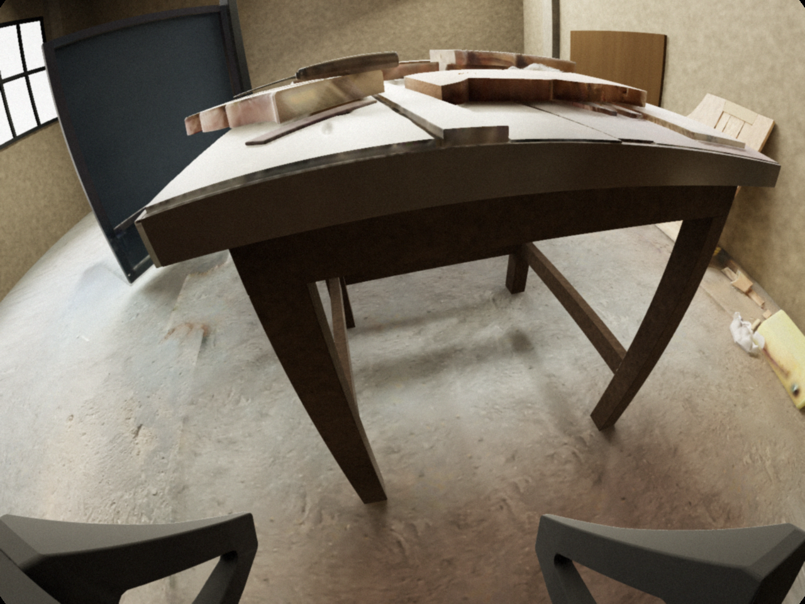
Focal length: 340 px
the purple strip at pixel column 328, row 113 L/R of the jaws: left
depth at the purple strip at pixel column 328, row 113 (centimetres): 31.4
the spot at pixel column 274, row 338 side relative to gripper (left/right): left
claw tip to the spot at pixel column 386, row 148 distance (centimetres): 20.4
the spot at pixel column 302, row 255 target offset from the gripper tips (centimetres; positive means right and down and forward): [-8.7, -12.4, +20.5]
